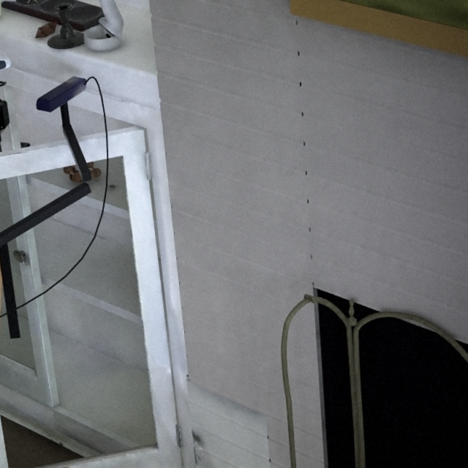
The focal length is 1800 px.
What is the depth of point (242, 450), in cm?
434.1
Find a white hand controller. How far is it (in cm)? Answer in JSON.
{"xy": [108, 28], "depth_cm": 416.3}
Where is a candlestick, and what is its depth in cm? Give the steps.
Location: (70, 39)
Edge pixels: (65, 2), (65, 48)
Apparent size = 48 − 2 = 46 px
True size ≈ 11.0 cm
Distance = focal length × true size ÷ apparent size = 1800 × 11.0 ÷ 46 = 430.4 cm
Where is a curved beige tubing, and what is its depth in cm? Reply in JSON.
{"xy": [358, 455], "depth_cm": 402.3}
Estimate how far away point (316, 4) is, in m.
3.52
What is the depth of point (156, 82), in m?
4.01
